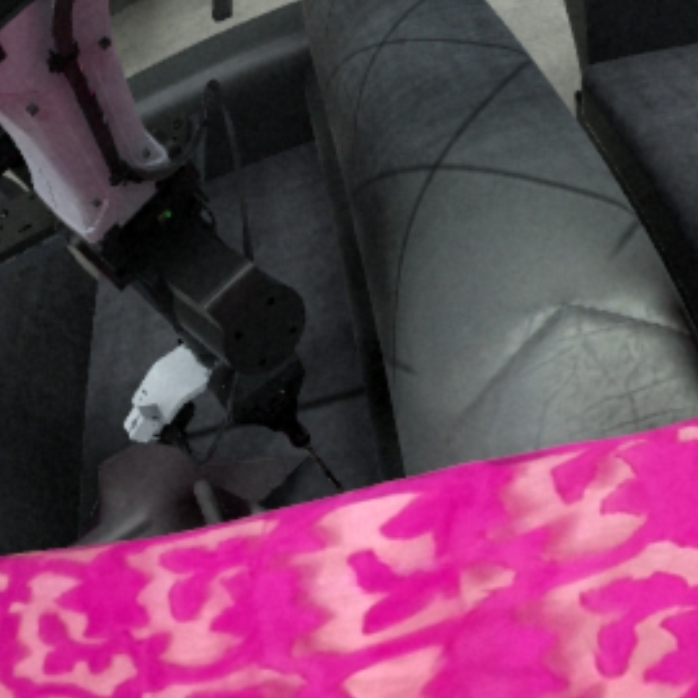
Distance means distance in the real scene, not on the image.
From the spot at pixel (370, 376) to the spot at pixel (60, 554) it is 36 cm.
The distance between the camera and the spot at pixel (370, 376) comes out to 59 cm.
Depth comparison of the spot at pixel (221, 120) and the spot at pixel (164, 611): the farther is the spot at pixel (221, 120).
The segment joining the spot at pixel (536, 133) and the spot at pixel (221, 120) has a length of 71 cm.
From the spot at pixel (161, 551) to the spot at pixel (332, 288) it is 59 cm.
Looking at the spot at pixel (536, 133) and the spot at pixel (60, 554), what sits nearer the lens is the spot at pixel (60, 554).
